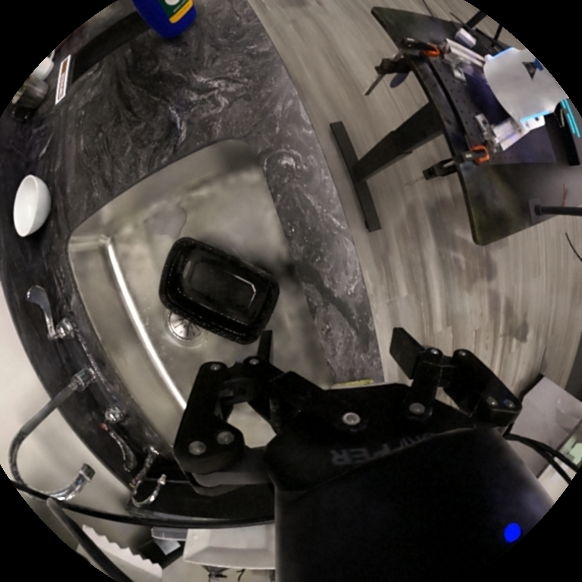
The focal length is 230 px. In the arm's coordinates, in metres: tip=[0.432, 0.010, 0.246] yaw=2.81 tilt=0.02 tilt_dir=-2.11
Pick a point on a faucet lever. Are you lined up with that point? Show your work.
Faucet lever: pixel (39, 293)
Where the gripper would land: (309, 288)
Error right in the image ≈ -0.437 m
Error up in the image ≈ 0.012 m (measured in the arm's xy plane; from this camera angle, the point appears below the landing spot)
Image right, in the arm's axes = (cos(yaw), sin(yaw)) = (cos(2.81), sin(2.81)) = (-0.946, 0.326)
Image up, in the arm's axes = (-sin(yaw), cos(yaw)) = (-0.326, -0.946)
Move = error right × image right + error up × image up = -0.437 × (-0.946, 0.326) + 0.012 × (-0.326, -0.946) = (0.409, -0.154) m
New position = tip + move = (0.432, 0.010) + (0.409, -0.154) = (0.841, -0.144) m
Length of the move = √(0.409² + (-0.154)²) = 0.437 m
Lined up (within 0.02 m)? 0.437 ≥ 0.02, so no
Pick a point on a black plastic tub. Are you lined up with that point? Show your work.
Black plastic tub: pixel (234, 305)
Where the gripper would land: (309, 288)
Error right in the image ≈ -0.136 m
Error up in the image ≈ -0.067 m
Image right, in the arm's axes = (cos(yaw), sin(yaw)) = (cos(2.81), sin(2.81)) = (-0.946, 0.326)
Image up, in the arm's axes = (-sin(yaw), cos(yaw)) = (-0.326, -0.946)
Move = error right × image right + error up × image up = -0.136 × (-0.946, 0.326) + (-0.067) × (-0.326, -0.946) = (0.150, 0.019) m
New position = tip + move = (0.432, 0.010) + (0.150, 0.019) = (0.582, 0.029) m
Length of the move = √(0.150² + 0.019²) = 0.151 m
Lined up (within 0.02 m)? 0.151 ≥ 0.02, so no
